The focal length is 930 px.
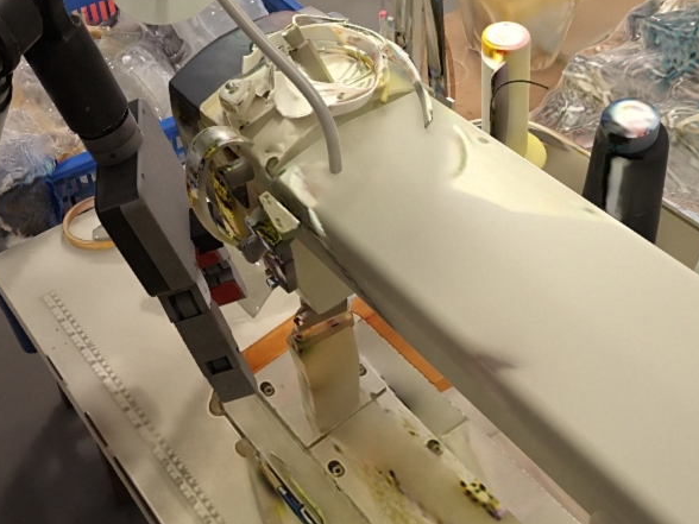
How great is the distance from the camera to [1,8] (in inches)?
23.52

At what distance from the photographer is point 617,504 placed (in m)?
0.430

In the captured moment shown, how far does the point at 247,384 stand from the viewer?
0.869 metres

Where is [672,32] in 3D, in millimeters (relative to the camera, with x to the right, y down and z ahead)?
(384, -276, 1151)

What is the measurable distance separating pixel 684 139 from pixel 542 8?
0.328m

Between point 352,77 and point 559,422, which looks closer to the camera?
point 559,422

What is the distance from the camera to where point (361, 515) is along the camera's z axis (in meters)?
0.863

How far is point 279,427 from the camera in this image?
3.055 feet

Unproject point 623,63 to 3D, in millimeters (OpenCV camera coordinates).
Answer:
(340, -249, 1194)

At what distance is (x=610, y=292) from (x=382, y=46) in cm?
23.3

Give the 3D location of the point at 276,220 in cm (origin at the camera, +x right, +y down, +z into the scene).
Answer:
(-4.4, -2.5, 55.4)

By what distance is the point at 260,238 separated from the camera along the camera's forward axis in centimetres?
56.8

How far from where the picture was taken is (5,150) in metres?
1.056

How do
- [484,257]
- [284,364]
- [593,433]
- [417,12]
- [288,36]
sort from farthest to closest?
[417,12], [284,364], [288,36], [484,257], [593,433]

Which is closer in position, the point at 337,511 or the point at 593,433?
the point at 593,433

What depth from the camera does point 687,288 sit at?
1.583 ft

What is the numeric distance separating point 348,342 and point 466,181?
1.042 feet

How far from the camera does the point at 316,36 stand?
2.029ft

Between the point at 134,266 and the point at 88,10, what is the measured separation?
2.788ft

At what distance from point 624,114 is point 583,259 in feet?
0.403

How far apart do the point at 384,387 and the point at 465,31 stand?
668 millimetres

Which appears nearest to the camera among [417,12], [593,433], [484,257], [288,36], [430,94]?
[593,433]

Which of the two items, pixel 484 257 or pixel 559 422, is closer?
pixel 559 422
